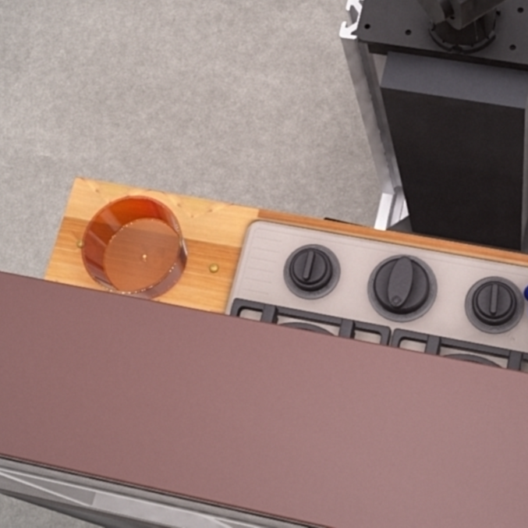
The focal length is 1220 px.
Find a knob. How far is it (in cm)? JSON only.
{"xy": [391, 285], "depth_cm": 106.8}
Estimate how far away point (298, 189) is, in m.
1.769
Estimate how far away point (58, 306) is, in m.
0.628
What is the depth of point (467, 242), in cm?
155.0
